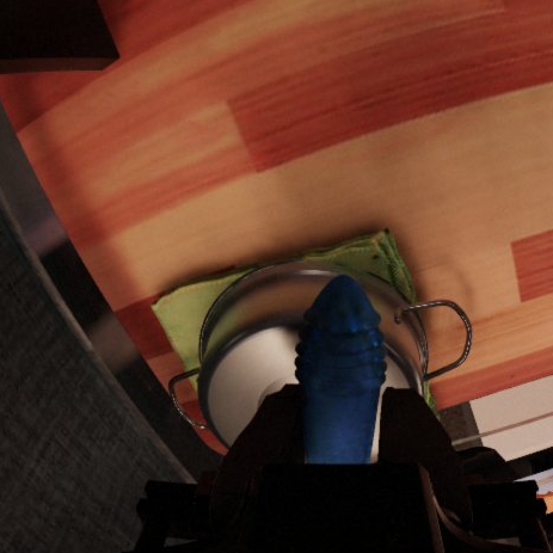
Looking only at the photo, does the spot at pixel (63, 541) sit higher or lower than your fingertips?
Lower

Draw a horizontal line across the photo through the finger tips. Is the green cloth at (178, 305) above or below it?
Above

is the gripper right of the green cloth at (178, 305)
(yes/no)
Yes

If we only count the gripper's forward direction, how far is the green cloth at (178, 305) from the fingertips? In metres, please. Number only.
0.05

